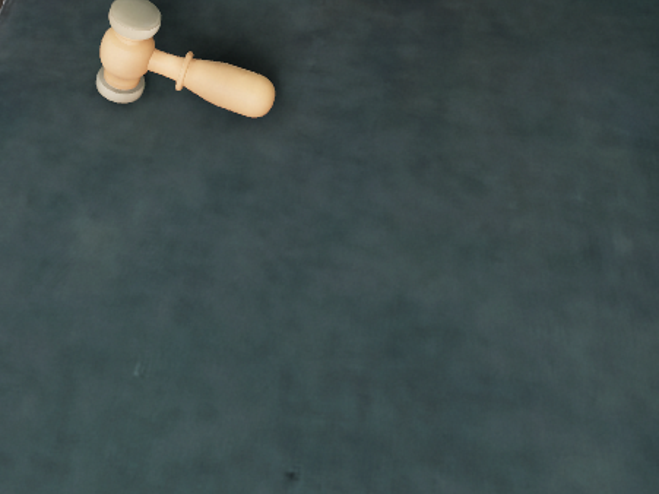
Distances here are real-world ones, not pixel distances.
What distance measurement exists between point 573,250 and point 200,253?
236mm

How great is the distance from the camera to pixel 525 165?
62.8cm

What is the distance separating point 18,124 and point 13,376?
0.185m

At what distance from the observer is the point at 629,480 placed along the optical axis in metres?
0.522

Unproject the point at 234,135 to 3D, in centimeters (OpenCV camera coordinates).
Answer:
(-6.5, -7.7, 62.9)

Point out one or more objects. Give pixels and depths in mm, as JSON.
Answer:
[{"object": "wooden mallet", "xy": [124, 53], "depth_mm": 595}]

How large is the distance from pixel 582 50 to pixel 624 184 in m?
0.122

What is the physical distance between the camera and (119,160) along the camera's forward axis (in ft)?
2.013

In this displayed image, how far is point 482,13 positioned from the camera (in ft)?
2.296

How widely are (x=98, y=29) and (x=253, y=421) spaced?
324mm

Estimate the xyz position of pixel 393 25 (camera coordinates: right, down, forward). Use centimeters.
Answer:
(4.9, -16.7, 68.9)

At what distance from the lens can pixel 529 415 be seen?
53.8 centimetres

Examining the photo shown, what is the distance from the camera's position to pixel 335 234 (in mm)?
592

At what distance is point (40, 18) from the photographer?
2.219ft

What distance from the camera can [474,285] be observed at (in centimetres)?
57.8

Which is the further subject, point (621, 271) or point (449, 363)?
point (621, 271)

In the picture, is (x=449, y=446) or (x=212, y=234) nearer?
(x=449, y=446)
